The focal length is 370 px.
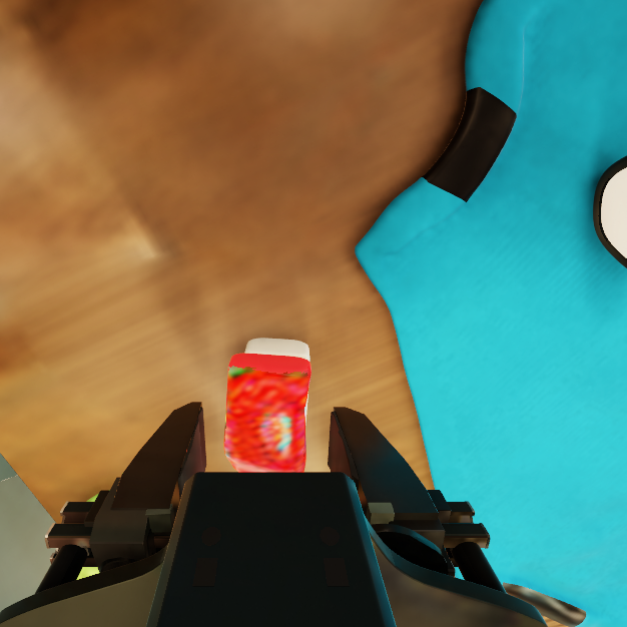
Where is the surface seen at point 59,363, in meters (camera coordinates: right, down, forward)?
(-0.106, 0.019, 0.140)

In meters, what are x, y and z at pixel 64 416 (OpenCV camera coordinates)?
(-0.109, 0.043, 0.148)

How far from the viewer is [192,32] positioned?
0.365 ft

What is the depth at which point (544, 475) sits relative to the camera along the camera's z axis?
187 mm

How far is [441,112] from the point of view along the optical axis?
13.1cm

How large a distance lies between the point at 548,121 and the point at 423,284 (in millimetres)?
65

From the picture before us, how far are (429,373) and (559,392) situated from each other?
2.21 inches

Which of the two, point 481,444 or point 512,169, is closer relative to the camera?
point 512,169

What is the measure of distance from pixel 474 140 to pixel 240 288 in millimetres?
93

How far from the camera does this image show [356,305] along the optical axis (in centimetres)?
15.0

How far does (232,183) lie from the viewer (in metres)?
0.13

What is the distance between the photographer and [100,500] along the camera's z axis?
87mm

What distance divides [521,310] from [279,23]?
0.13 meters

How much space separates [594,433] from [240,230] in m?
0.17

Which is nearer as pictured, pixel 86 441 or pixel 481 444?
pixel 86 441

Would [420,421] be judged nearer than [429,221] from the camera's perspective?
No

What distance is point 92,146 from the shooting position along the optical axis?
0.12 m

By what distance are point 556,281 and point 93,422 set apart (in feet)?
0.64

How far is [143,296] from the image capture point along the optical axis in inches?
5.35

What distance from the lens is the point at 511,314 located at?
6.19 inches

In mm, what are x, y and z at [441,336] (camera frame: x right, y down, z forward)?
(47, 7, 156)
